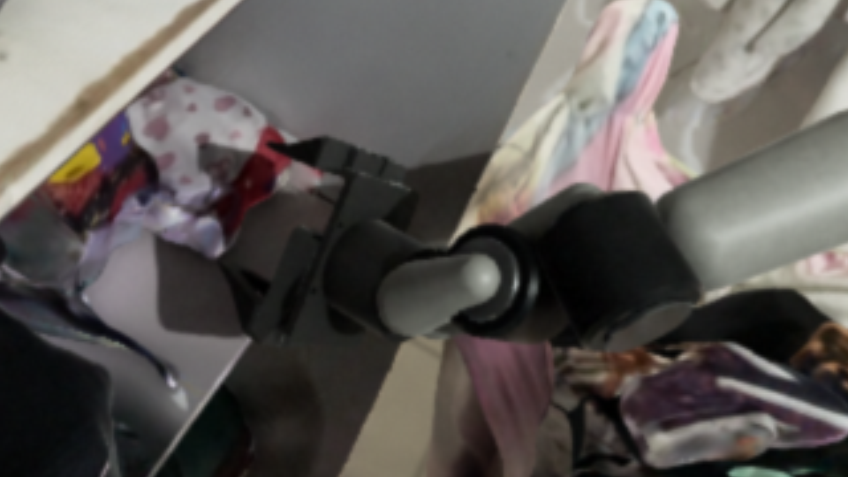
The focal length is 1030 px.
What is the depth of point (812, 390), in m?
0.971
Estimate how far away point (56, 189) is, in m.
0.632
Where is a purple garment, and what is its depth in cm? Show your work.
Position in the image: (743, 422)
Opposite edges: (626, 421), (817, 384)
Size in pixels = sqrt((817 - 626)**2 + (421 - 384)**2) = 195 px
Real size ~ 18.7 cm
Distance from the camera = focal length * real size / size in pixels = 1030 * 18.7 / 195 = 98.8 cm
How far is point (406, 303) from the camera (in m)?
0.533
